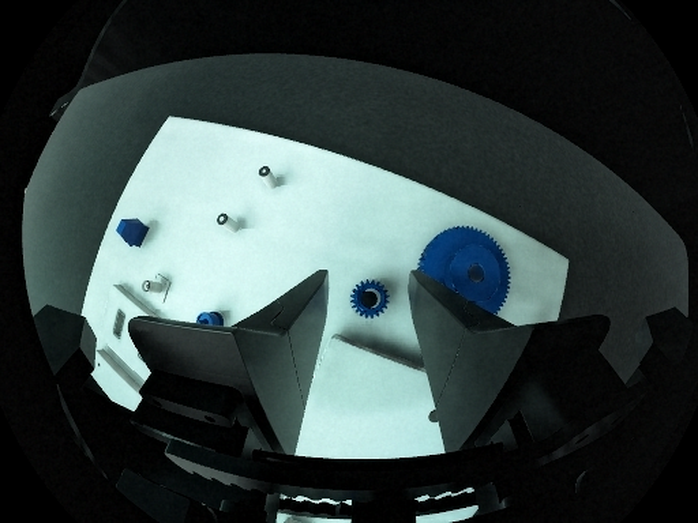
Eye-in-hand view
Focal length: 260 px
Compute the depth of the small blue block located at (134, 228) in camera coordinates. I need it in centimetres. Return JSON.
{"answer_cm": 14.8}

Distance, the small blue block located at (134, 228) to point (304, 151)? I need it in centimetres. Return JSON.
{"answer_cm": 14.3}

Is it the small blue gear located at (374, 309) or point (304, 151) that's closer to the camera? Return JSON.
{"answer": "small blue gear located at (374, 309)"}

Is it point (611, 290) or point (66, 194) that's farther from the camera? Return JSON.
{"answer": "point (66, 194)"}

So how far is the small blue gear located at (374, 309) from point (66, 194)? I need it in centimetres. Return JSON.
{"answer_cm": 41.1}

